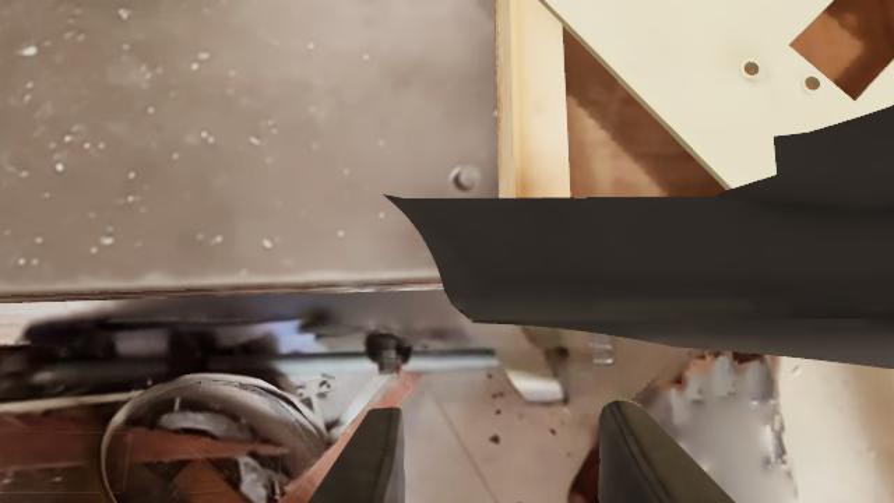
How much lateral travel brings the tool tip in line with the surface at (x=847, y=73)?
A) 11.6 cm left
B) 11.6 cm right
B
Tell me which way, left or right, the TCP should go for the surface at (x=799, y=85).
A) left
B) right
B
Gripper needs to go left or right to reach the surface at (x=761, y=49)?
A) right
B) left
A
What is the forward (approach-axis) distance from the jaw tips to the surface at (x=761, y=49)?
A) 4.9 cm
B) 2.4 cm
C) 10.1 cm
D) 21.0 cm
C
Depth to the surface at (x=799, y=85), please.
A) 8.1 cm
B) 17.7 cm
B
